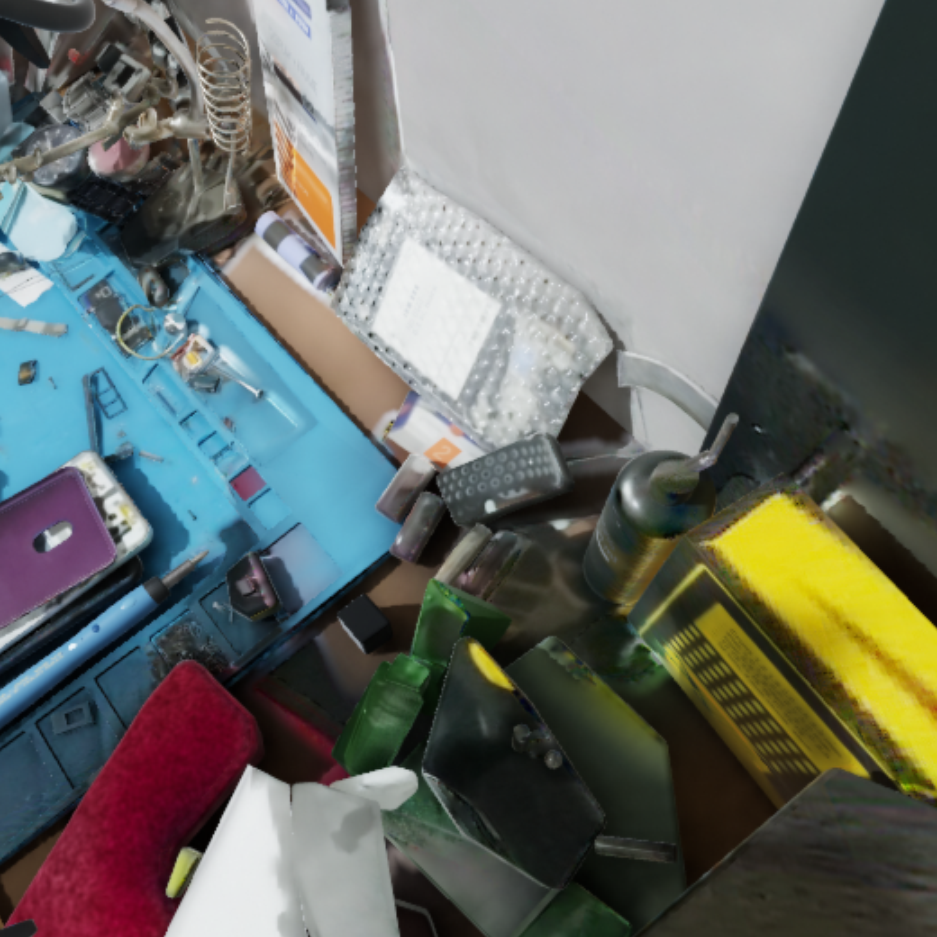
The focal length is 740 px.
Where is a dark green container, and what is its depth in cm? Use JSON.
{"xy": [573, 855], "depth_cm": 26.0}
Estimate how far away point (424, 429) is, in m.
0.41
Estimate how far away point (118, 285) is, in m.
0.49
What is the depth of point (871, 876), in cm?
19.5
